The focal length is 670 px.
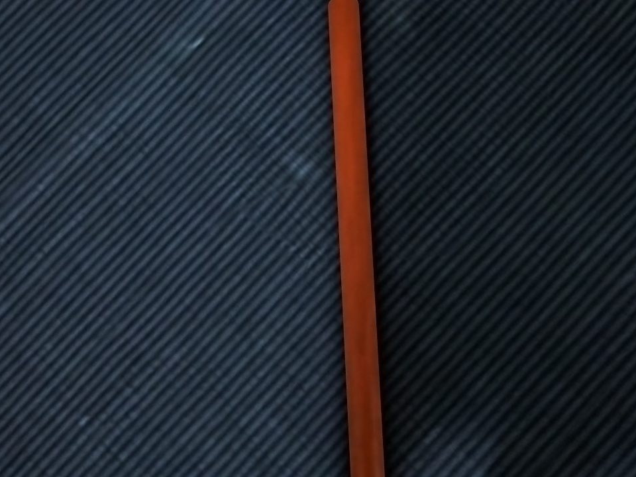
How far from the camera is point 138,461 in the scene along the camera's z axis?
0.575 feet

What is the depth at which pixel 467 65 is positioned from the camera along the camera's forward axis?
182mm

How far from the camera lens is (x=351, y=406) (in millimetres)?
166

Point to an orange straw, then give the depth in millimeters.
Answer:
(360, 382), 165 millimeters

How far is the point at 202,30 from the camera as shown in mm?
189

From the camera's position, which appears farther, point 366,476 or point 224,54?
point 224,54

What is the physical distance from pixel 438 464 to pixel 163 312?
0.082 metres

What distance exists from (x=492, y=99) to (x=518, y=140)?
0.043 ft

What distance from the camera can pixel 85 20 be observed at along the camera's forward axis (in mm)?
193

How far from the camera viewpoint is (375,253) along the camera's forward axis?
0.582ft

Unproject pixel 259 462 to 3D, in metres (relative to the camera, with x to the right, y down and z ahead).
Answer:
(-0.015, 0.058, 0.173)

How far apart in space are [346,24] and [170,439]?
0.119m

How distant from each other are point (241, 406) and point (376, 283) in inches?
1.87

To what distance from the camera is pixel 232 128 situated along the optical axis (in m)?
0.185

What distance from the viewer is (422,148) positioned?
180 mm

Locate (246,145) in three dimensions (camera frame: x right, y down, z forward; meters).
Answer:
(-0.020, -0.026, 0.184)

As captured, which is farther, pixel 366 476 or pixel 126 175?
pixel 126 175
